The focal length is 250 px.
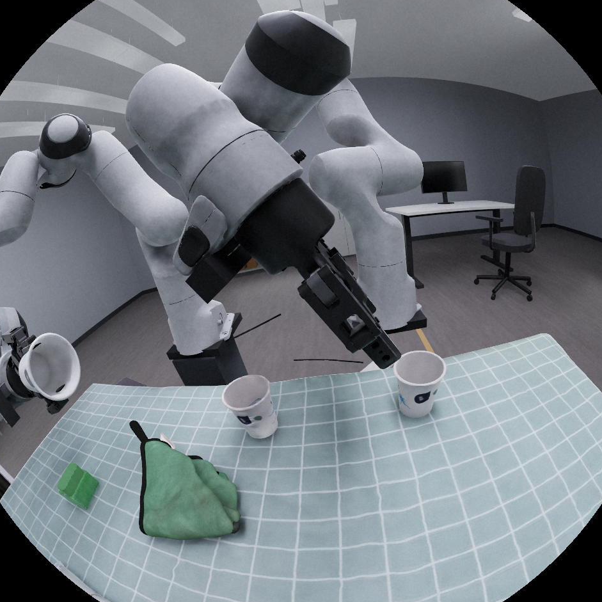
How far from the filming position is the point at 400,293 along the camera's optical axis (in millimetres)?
505

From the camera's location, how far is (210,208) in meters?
0.161

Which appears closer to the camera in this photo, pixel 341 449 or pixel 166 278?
pixel 341 449

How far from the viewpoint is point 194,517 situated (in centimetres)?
19.0

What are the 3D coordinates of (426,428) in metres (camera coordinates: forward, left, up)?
(0.289, -0.175, -0.178)

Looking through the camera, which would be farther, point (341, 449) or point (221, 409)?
point (221, 409)

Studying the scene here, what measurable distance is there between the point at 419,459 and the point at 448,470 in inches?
1.63

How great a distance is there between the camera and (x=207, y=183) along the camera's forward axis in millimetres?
153

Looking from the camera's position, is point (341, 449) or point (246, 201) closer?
point (246, 201)

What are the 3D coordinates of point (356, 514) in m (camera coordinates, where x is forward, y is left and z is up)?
(0.209, -0.063, -0.244)

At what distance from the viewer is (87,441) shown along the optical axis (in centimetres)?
33.8

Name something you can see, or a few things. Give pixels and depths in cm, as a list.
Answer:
- crumpled green towel (198, 489): 21.8 cm
- green toy block (87, 480): 22.8 cm
- paper cup (47, 367): 20.2 cm

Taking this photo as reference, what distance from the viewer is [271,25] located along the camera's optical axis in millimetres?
107

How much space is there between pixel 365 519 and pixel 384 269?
432 mm

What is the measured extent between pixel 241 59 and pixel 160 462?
18.38 inches

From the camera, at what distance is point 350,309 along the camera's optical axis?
0.505 ft

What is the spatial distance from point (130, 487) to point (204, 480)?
0.160m

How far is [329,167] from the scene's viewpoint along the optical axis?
0.399 m
